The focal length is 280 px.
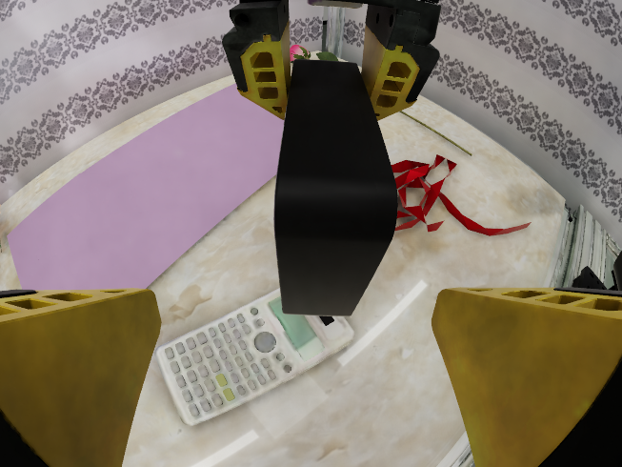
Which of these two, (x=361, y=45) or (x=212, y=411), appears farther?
(x=361, y=45)

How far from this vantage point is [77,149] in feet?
1.302

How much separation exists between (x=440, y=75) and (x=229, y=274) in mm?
594

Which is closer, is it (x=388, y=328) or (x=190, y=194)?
(x=388, y=328)

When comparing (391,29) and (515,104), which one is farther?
(515,104)

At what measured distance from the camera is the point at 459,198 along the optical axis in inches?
14.22

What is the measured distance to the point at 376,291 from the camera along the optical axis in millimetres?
276

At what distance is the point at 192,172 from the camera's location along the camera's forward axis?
35.2 centimetres

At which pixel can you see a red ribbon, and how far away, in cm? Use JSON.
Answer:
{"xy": [411, 173], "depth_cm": 36.3}

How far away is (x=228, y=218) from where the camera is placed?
318 mm

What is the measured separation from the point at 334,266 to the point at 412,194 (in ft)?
0.936

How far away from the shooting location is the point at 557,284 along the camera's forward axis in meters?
0.306

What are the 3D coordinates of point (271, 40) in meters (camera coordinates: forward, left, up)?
(0.099, 0.015, 0.082)

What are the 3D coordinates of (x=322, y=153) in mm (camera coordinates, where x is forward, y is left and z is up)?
(98, -4, 29)

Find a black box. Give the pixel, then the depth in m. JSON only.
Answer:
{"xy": [333, 196], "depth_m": 0.089}

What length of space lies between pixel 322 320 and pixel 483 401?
199mm

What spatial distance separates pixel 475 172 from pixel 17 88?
78.6cm

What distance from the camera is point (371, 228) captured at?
9.2 centimetres

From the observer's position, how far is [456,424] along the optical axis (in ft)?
0.648
